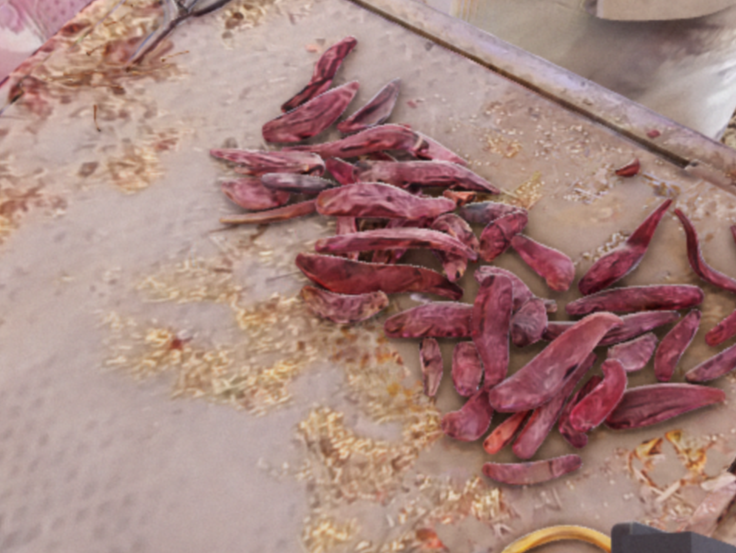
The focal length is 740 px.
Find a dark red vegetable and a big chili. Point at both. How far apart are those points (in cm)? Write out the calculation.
Dark red vegetable: pixel (514, 224), depth ≈ 74.3 cm
Big chili: pixel (591, 329), depth ≈ 66.3 cm
Gap in the image plane ≈ 12.0 cm
Depth gap = 74.3 − 66.3 = 8.0 cm
Distance = √(gap in the image plane² + depth gap²) = √(12.0² + 8.0²) = 14.4 cm
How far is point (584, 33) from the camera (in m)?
1.003
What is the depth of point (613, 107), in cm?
80.9
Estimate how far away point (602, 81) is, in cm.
111.4
